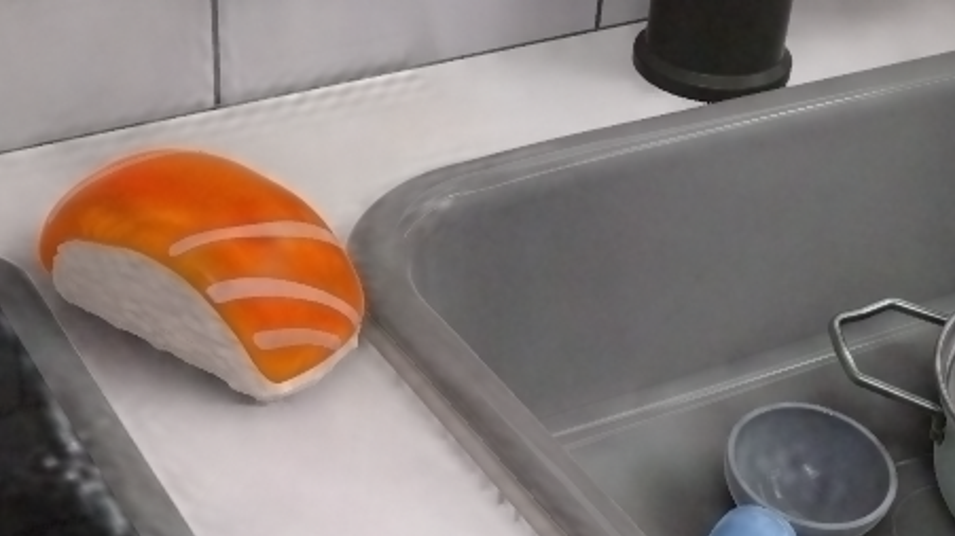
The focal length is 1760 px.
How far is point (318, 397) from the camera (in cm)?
30.5
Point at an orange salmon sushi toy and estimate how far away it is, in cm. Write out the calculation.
Location: (155, 248)
Edges: (70, 188), (357, 339)
Size in pixels = sqrt((357 - 70)**2 + (339 - 188)**2) = 324 px
Physical size ~ 5.7 cm
Depth = focal length * physical size / size in pixels = 1760 * 5.7 / 324 = 31.0 cm
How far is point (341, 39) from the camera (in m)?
0.388
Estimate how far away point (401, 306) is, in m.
0.318
